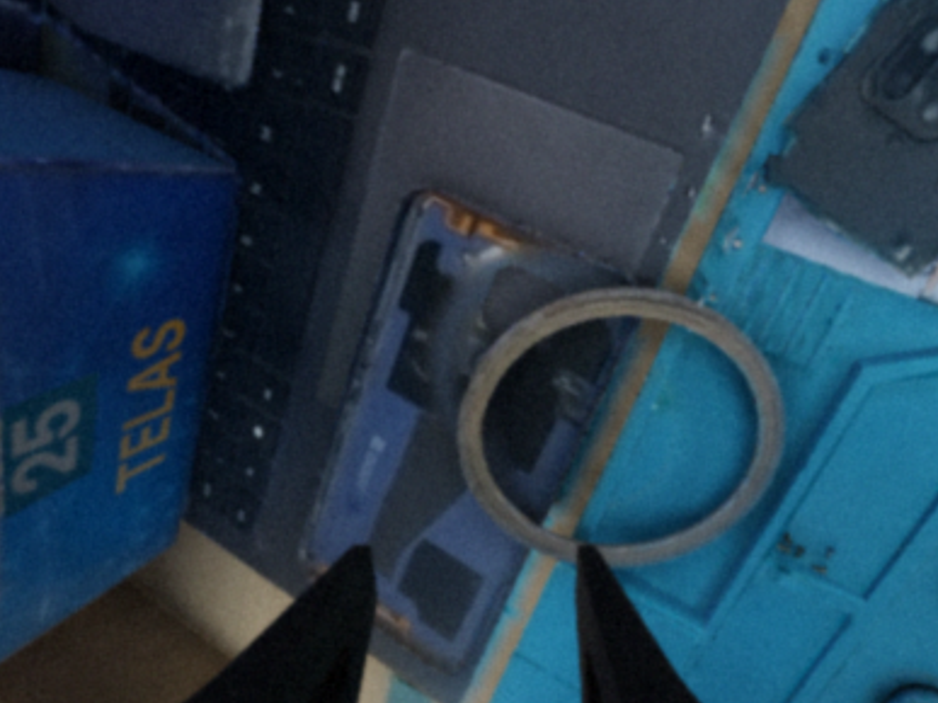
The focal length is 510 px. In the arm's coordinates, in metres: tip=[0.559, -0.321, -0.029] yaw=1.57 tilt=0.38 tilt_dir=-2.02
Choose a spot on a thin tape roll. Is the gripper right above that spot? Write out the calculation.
Thin tape roll: at (517, 527)
Going straight down, the gripper lands at: (563, 427)
Error right in the image ≈ -0.011 m
Error up in the image ≈ -0.030 m
Image right, in the arm's axes = (cos(yaw), sin(yaw)) = (cos(1.57), sin(1.57)) = (0.001, 1.000)
Image up, in the arm's axes = (-sin(yaw), cos(yaw)) = (-1.000, 0.001)
Move = error right * image right + error up * image up = -0.011 * (0.001, 1.000) + (-0.030) * (-1.000, 0.001) = (0.030, -0.011) m
Goal = tip + move = (0.559, -0.321) + (0.030, -0.011) = (0.589, -0.332) m
Distance to move = sqrt(0.030^2 + (-0.011)^2) = 0.032 m
Lined up (within 0.02 m)? 0.032 >= 0.02, so no
